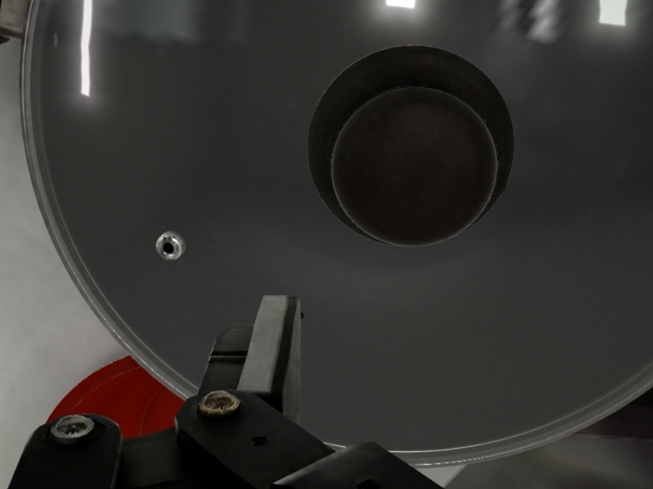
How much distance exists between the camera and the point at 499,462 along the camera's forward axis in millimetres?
1152

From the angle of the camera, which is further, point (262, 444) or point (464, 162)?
point (464, 162)

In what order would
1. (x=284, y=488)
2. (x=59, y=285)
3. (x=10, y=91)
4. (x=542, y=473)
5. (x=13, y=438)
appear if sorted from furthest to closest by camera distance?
(x=542, y=473) → (x=13, y=438) → (x=59, y=285) → (x=10, y=91) → (x=284, y=488)

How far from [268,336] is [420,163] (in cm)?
10.4

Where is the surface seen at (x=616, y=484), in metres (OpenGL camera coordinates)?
(0.371, -0.307, -1.119)

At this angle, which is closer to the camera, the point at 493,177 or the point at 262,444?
the point at 262,444

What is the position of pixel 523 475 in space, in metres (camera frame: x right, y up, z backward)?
(0.255, -0.298, -1.129)

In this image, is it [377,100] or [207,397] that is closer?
[207,397]

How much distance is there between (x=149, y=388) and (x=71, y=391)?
0.198 feet

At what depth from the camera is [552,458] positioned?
116.7cm

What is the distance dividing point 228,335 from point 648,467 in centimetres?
113.8

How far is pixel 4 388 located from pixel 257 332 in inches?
13.61

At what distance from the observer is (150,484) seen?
4.28 inches

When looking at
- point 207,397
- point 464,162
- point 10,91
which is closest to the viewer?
point 207,397

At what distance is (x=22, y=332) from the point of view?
0.432 metres

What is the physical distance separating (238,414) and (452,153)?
0.431 feet

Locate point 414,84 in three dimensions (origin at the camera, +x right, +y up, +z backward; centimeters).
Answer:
(2.4, 4.4, -24.3)

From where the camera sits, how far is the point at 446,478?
452mm

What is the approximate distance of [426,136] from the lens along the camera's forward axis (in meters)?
0.228

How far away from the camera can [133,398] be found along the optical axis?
1.415ft

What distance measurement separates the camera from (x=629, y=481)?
3.690 ft

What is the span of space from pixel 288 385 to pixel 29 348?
1.112 ft

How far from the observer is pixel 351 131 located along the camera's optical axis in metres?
0.232
